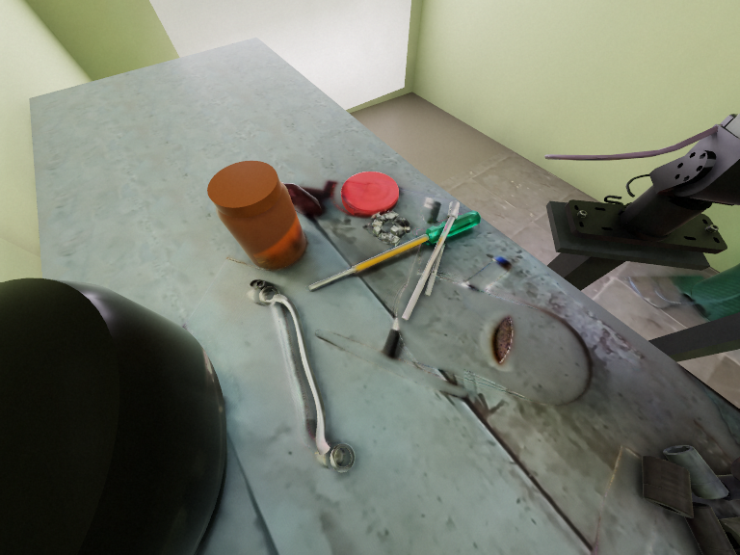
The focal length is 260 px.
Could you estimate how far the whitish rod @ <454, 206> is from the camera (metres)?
approx. 0.407 m
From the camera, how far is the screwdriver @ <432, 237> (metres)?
approx. 0.410 m
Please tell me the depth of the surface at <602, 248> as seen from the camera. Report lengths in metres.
approx. 0.401 m
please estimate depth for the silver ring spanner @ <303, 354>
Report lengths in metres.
approx. 0.319 m
